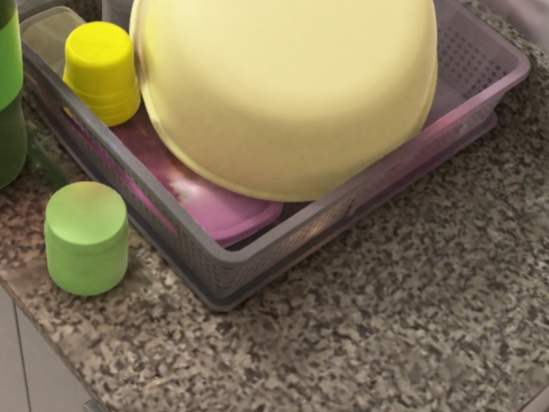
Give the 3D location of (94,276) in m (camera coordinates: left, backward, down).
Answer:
(0.161, -0.832, 0.063)

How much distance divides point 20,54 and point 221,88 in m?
0.180

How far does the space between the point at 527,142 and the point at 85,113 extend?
1.641 ft

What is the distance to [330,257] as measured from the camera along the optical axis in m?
0.925

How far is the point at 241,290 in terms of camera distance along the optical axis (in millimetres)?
885

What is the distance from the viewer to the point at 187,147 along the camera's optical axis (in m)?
0.872

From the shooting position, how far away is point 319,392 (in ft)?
2.739

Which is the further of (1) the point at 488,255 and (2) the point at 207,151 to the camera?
(1) the point at 488,255

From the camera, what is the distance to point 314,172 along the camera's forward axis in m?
0.852

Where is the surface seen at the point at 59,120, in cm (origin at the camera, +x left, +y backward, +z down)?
(22.2, -96.1, -8.8)

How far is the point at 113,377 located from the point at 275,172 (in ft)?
0.761

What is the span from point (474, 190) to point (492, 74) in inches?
5.17

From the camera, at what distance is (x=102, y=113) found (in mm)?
898

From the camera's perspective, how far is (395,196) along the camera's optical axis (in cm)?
98.3

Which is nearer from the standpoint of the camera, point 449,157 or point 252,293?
point 252,293

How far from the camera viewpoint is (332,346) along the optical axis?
865mm
